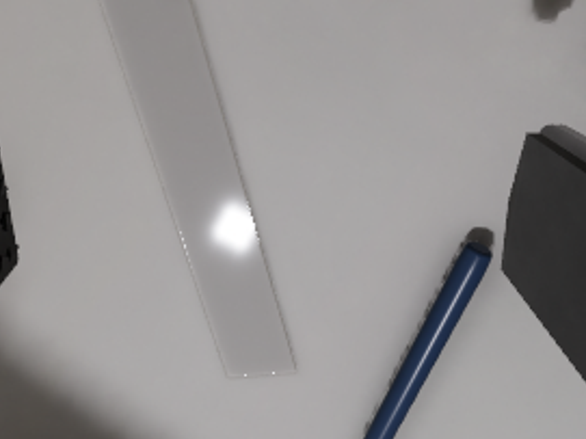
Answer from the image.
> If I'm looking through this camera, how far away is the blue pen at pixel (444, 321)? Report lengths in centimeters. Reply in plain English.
The blue pen at pixel (444, 321) sits 16.7 centimeters from the camera.
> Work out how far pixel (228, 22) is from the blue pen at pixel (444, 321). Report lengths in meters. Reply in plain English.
The real-world distance between pixel (228, 22) and the blue pen at pixel (444, 321) is approximately 0.104 meters.
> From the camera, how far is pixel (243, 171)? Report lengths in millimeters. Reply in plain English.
From the lens, pixel (243, 171) is about 161 millimeters away.
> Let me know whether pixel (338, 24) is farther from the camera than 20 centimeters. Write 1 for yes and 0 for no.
0
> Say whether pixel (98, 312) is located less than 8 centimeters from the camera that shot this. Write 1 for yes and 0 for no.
0
